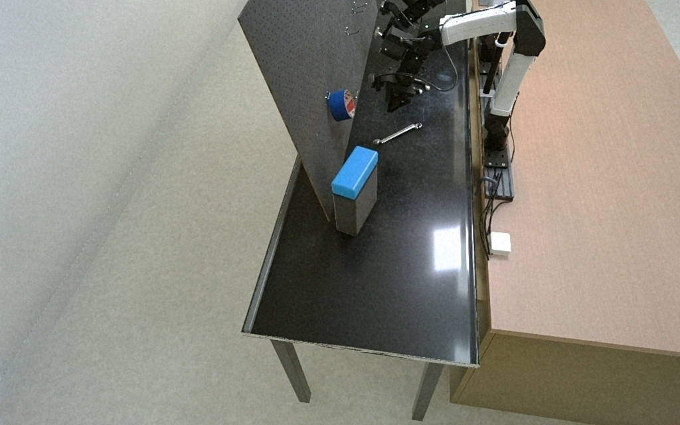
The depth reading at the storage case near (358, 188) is 1.1 m.
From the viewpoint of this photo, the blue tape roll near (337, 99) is 1.2 m away.
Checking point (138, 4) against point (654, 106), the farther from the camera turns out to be point (138, 4).
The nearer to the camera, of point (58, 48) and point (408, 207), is point (408, 207).
